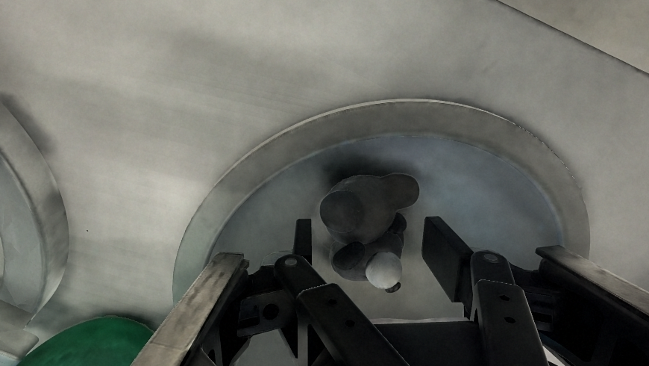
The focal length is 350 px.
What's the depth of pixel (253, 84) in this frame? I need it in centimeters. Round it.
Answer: 10 cm.
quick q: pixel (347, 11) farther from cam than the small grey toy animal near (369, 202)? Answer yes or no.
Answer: No.
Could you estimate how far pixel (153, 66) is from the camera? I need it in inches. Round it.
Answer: 4 in.
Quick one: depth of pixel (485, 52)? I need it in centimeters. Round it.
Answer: 11 cm.
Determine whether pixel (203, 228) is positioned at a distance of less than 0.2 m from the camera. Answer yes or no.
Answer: Yes.
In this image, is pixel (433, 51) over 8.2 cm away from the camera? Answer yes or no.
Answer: Yes.
